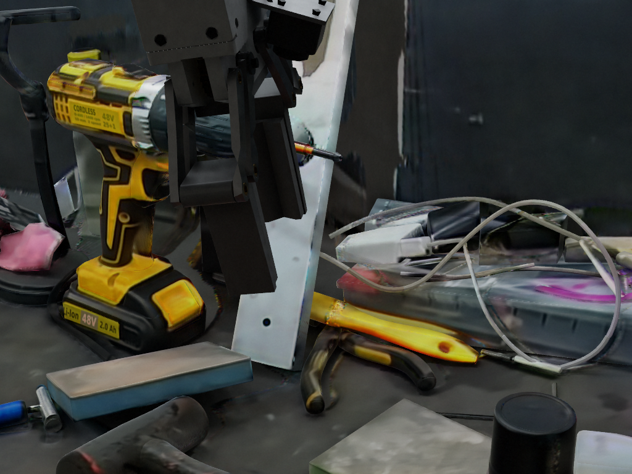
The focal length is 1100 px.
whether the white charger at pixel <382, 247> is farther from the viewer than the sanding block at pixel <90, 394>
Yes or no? Yes.
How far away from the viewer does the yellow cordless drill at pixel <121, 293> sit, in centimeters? 83.0
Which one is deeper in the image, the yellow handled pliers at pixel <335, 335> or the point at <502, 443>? yellow handled pliers at pixel <335, 335>
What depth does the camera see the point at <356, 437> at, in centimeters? 70.5
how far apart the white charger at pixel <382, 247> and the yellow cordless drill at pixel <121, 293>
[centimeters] 20.9
